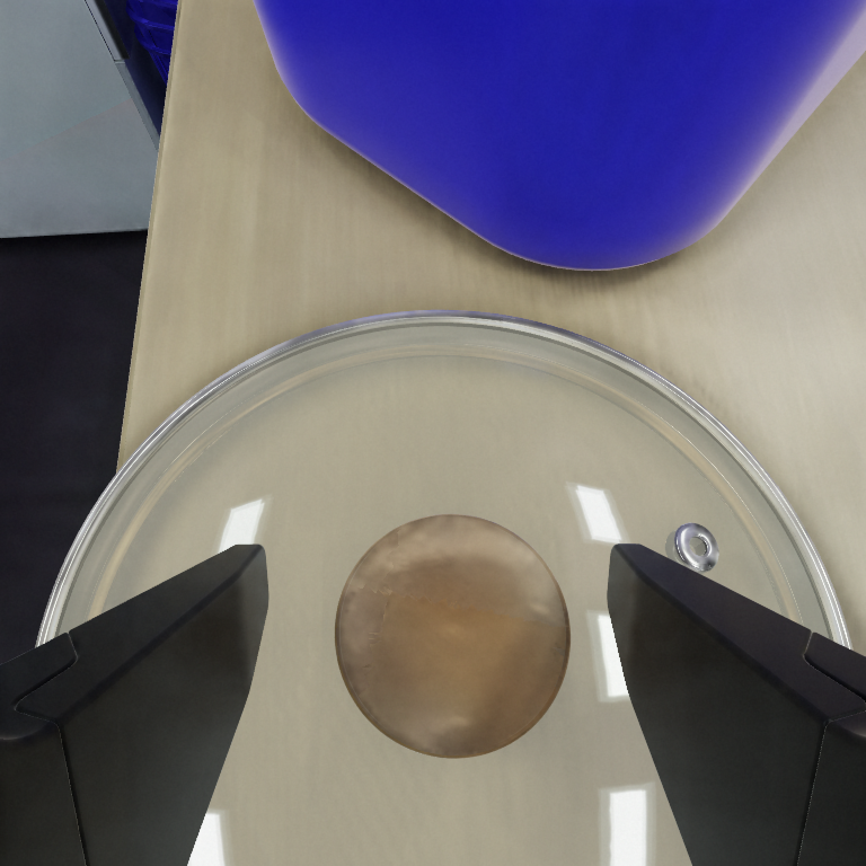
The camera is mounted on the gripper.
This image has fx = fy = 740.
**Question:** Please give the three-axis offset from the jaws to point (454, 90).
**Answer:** 0.4 cm right, 7.5 cm up and 7.3 cm forward from the fingertips.

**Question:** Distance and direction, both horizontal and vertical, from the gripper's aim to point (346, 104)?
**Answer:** The move is 2.3 cm left and 7.6 cm up.

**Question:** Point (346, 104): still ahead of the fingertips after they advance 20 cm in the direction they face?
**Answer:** No.

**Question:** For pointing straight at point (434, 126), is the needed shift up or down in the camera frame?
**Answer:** Needs to go up.

